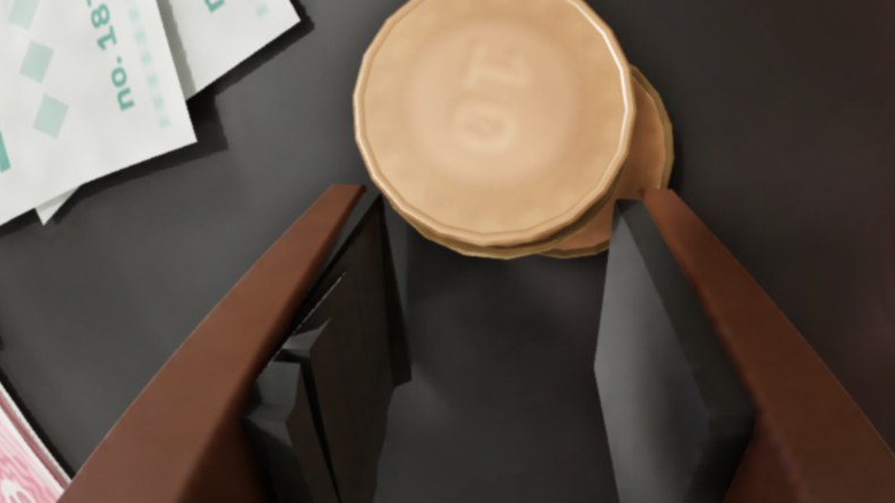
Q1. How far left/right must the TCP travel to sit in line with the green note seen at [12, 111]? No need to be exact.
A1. 9 centimetres to the left

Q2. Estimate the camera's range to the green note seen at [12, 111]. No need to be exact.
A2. 7 centimetres

